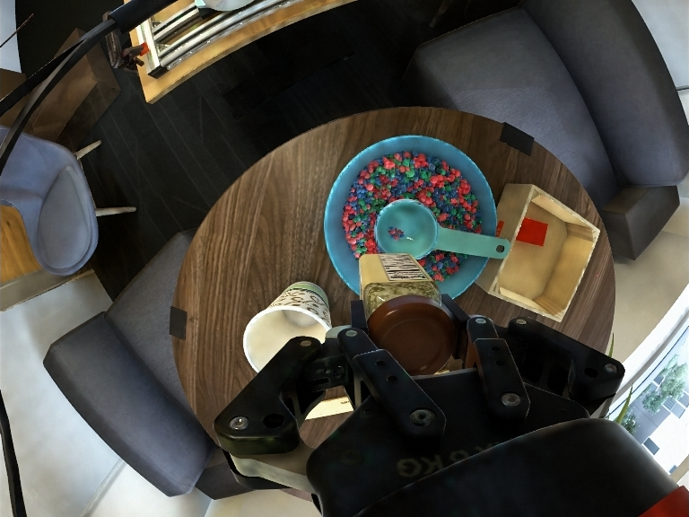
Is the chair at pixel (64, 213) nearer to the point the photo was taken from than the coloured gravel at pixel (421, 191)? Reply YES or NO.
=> NO
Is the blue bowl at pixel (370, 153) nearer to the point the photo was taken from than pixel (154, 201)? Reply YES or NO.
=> YES
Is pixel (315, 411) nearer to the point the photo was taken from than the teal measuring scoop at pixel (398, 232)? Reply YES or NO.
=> NO
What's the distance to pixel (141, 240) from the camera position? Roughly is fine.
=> 1.42 meters
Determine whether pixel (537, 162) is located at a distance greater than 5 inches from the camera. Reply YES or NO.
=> YES
